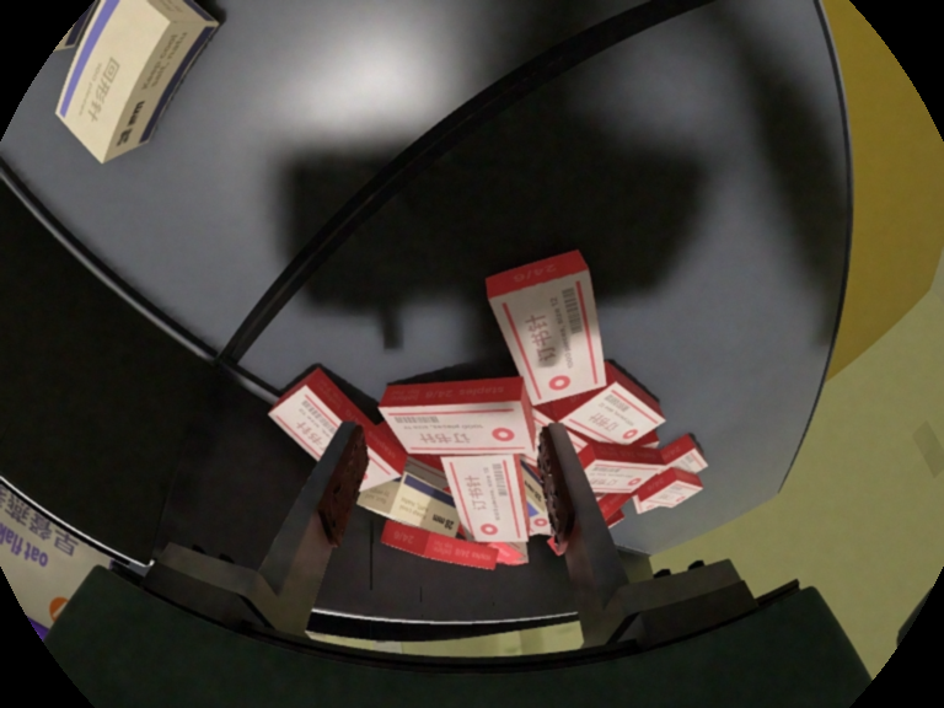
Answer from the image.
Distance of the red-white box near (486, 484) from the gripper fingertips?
That's about 2.9 in.
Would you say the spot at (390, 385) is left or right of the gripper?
That's left.
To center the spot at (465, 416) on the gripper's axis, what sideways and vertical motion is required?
The gripper should go 0.2 in to the right and 0.4 in down.
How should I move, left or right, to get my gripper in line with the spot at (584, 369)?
It's right for the spot at (584, 369).
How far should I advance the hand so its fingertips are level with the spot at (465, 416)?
I'd say 1.4 in.
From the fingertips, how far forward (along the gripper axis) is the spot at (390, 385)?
The spot at (390, 385): 2.3 in.
